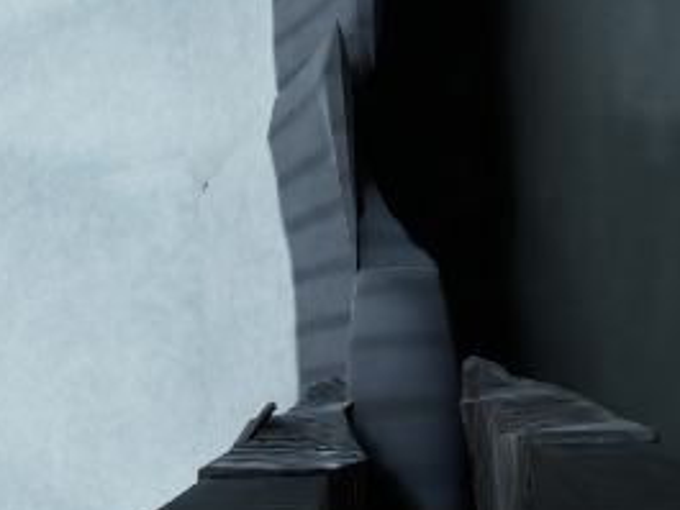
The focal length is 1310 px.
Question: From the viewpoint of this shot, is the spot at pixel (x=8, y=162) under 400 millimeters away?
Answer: yes

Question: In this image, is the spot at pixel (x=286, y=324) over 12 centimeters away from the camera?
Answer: yes

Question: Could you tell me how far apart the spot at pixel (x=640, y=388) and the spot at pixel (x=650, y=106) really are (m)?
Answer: 0.041 meters

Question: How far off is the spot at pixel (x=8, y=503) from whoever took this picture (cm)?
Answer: 26.7 centimeters

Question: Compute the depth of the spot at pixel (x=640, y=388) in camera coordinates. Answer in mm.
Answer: 192 millimeters

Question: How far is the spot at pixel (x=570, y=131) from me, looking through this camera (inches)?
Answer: 7.9 inches

